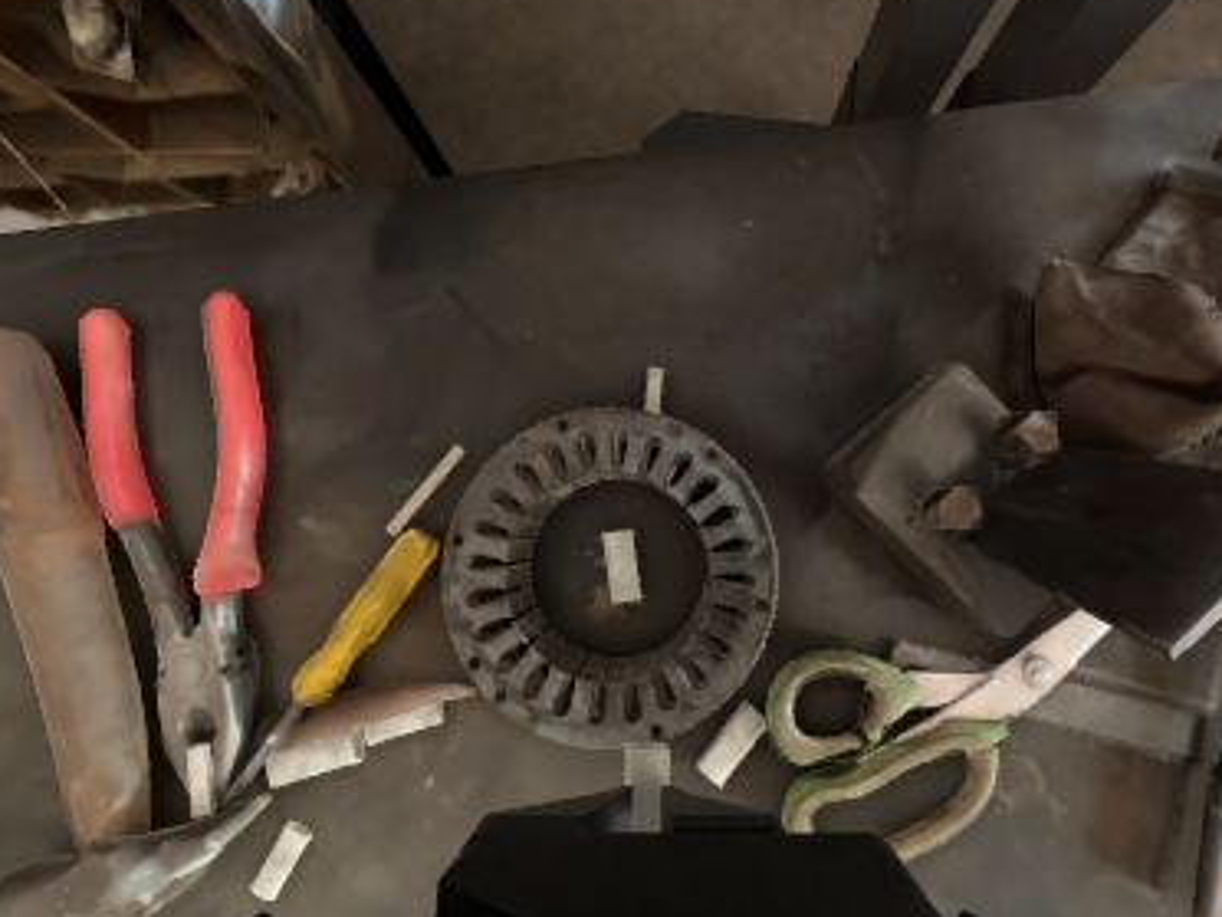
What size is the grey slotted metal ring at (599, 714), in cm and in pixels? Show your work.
Real size ≈ 12.9 cm
Edge pixels: (609, 408), (609, 749)
Size in the image = 749 − 408 = 341 px
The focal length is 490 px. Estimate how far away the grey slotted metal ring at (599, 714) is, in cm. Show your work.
Distance from the camera = focal length × real size ÷ size in the image = 490 × 12.9 ÷ 341 = 18.5 cm
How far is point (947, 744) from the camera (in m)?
0.20
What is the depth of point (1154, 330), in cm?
20.5
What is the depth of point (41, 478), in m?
0.20
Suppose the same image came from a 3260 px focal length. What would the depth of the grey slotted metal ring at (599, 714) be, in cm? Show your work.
Distance from the camera = focal length × real size ÷ size in the image = 3260 × 12.9 ÷ 341 = 123.3 cm
